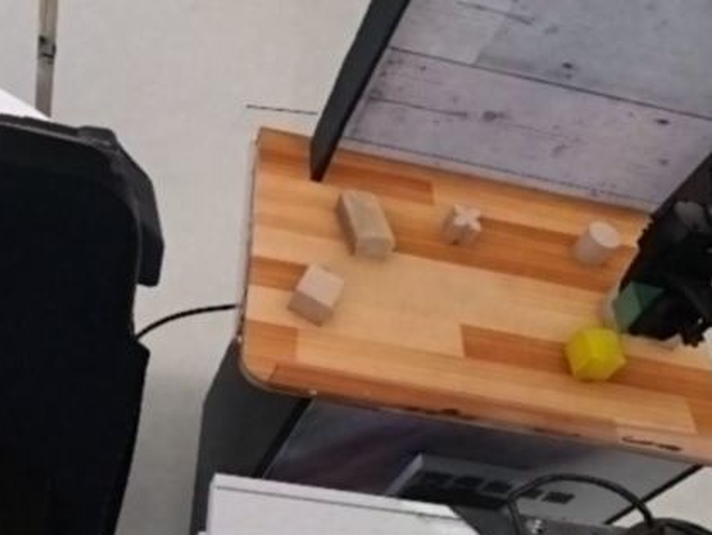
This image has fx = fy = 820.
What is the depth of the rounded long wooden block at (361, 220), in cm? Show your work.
True span ≈ 6.1 cm
Endpoints: (350, 189), (376, 258)
Apparent span = √((376 − 350)² + (258 − 189)²) = 74 px
Depth = focal length × true span / apparent span = 820 × 6.1 / 74 = 67.6 cm
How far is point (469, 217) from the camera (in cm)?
69.6
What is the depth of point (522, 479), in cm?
68.8
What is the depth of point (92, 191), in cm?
50.1
